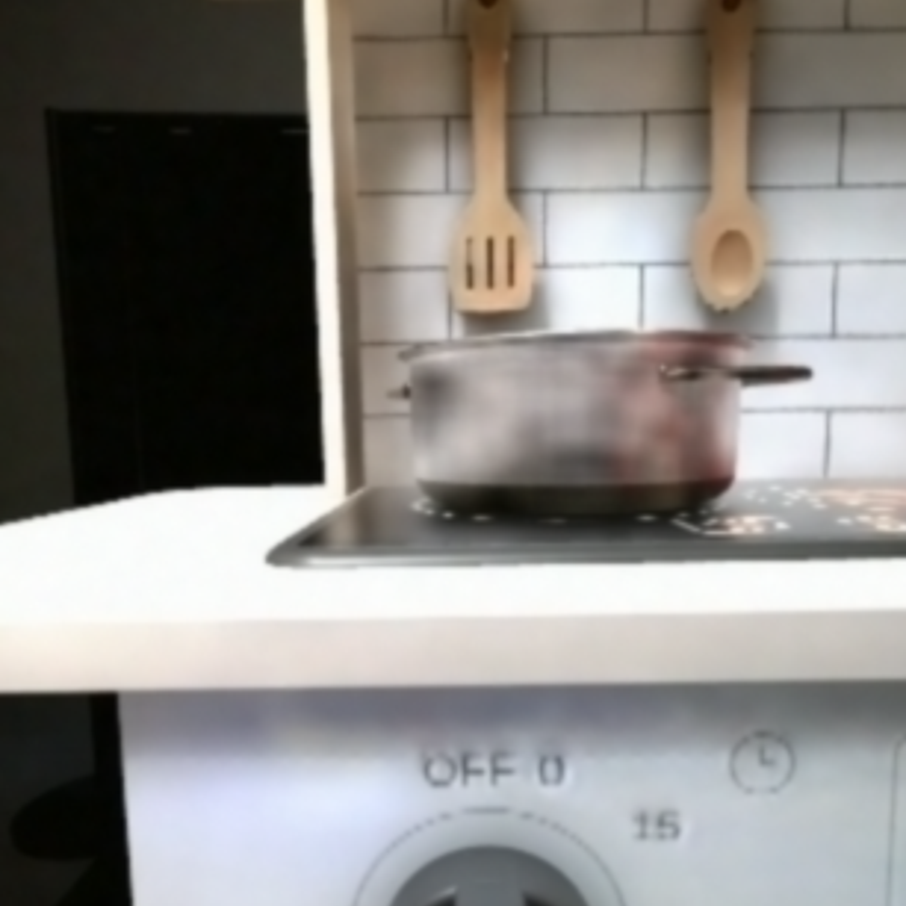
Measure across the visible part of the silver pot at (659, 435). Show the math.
Actual size ≈ 5.1 cm
Opposite edges: (599, 330), (599, 512)
Apparent size = 512 - 330 = 182 px
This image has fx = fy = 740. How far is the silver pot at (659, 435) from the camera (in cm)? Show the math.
Depth = focal length · actual size / apparent size = 740 · 5.1 / 182 = 20.7 cm
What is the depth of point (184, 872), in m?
0.137
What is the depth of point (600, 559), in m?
0.163
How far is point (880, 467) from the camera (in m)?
0.389
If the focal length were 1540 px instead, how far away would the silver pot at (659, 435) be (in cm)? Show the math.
Depth = focal length · actual size / apparent size = 1540 · 5.1 / 182 = 43.2 cm
